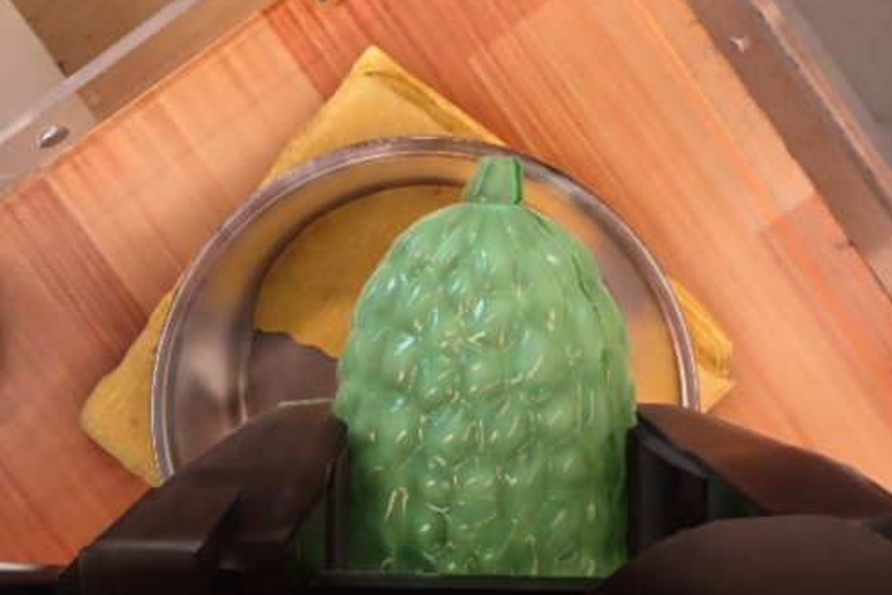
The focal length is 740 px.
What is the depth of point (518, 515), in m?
0.083
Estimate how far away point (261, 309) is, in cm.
15.6
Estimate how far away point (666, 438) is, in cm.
8.3
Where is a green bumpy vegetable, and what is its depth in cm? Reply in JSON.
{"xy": [444, 338], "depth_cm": 8.4}
